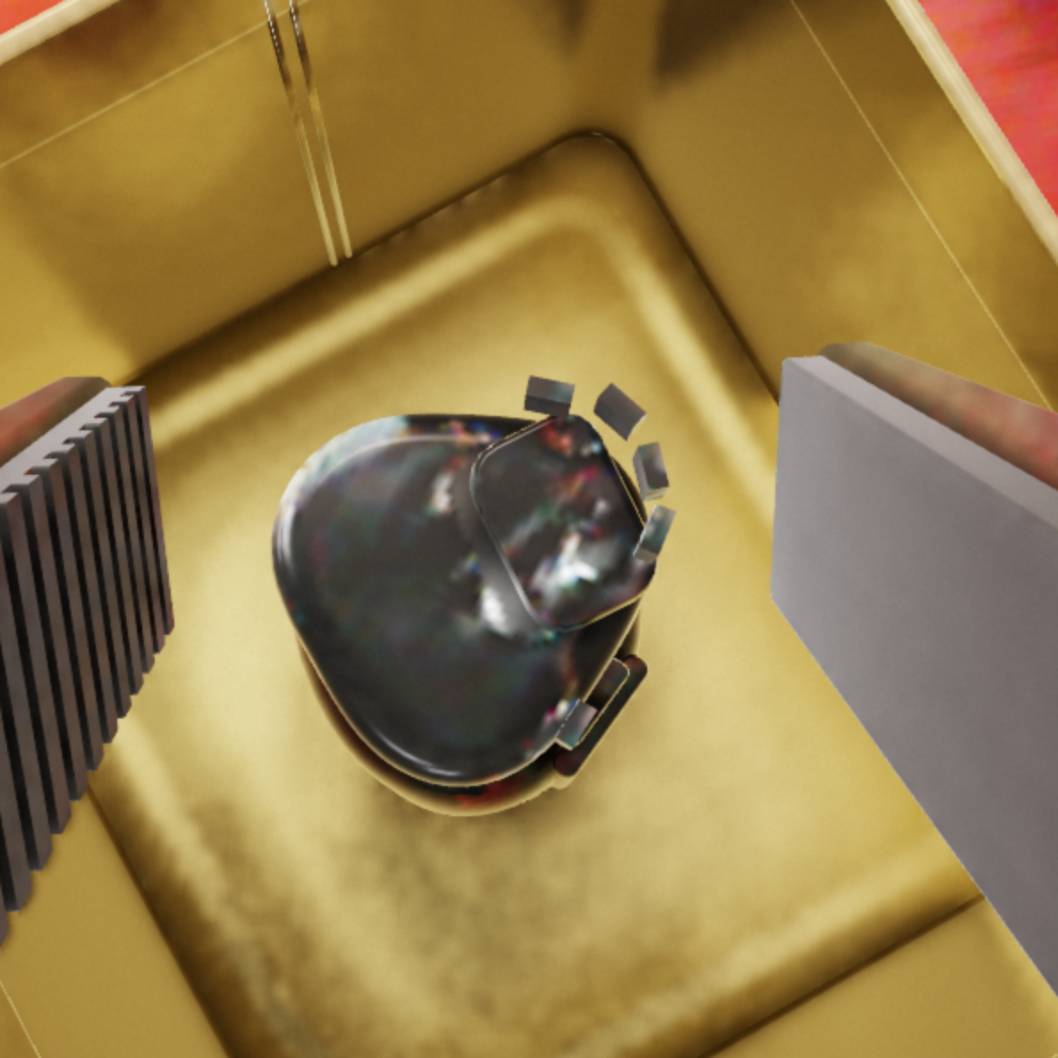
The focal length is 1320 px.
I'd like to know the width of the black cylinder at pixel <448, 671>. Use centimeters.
3.8 centimeters.

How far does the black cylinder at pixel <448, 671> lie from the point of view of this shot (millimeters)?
135 millimeters.

